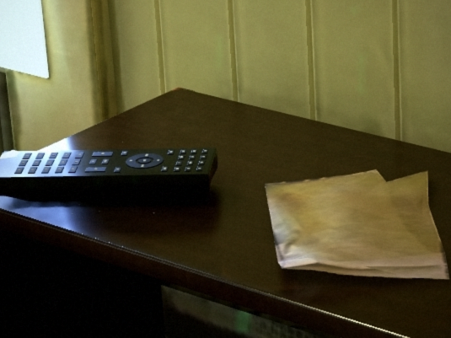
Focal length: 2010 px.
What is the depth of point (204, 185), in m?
1.416
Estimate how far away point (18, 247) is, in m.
1.520
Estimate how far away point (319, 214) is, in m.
1.383
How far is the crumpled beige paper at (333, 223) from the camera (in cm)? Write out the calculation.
Real size: about 11.2 cm
Endpoints: (271, 222), (434, 225)
Size in pixels = sqrt((434 - 271)^2 + (225 - 222)^2) = 163 px
Depth = focal length * real size / size in pixels = 2010 * 11.2 / 163 = 138.1 cm
